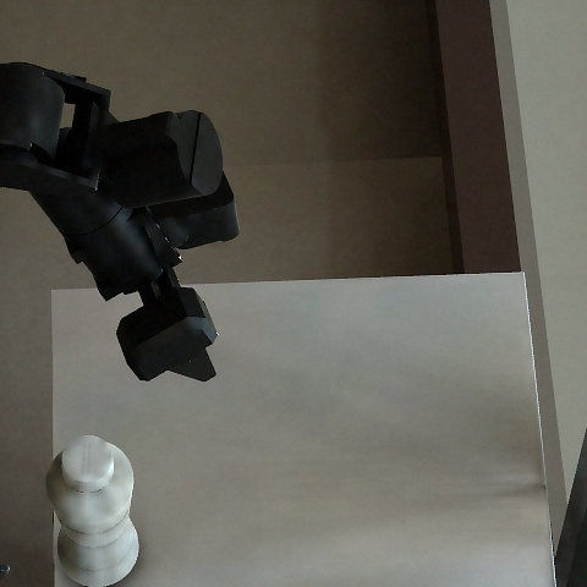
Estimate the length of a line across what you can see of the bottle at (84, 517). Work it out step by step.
Real size ≈ 5.5 cm
Edge pixels: (59, 522), (129, 509)
Size in the image = √((129 − 59)² + (522 − 509)²) = 71 px
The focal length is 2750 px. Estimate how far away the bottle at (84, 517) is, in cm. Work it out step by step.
Depth = focal length × real size ÷ size in the image = 2750 × 5.5 ÷ 71 = 213.0 cm
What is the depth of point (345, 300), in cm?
231.7
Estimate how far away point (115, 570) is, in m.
2.165
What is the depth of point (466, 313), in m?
2.316
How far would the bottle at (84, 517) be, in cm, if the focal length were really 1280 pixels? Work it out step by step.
Depth = focal length × real size ÷ size in the image = 1280 × 5.5 ÷ 71 = 99.2 cm
